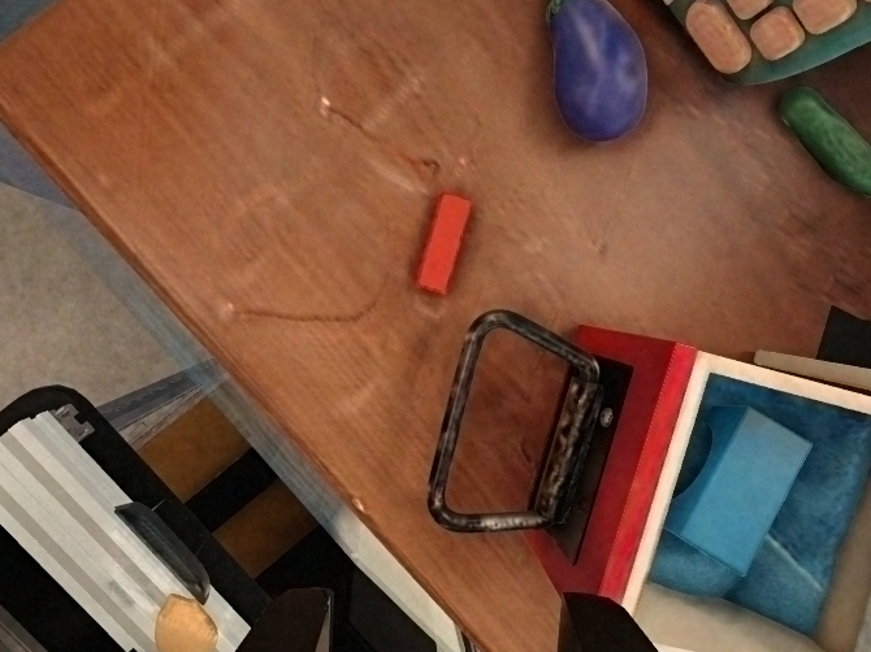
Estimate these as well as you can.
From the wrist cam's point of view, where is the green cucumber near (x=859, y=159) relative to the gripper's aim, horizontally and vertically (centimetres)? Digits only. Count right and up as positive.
[21.6, 10.5]
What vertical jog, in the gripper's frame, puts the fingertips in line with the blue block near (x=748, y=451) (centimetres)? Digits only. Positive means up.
-1.1
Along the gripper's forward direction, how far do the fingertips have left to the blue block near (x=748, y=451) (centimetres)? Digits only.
8.9
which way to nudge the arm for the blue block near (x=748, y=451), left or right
right
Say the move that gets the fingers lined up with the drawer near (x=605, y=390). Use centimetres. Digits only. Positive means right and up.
[7.1, 0.7]
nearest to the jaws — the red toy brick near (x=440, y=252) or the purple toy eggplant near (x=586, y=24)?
red toy brick
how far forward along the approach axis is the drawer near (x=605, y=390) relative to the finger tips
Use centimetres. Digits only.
10.8
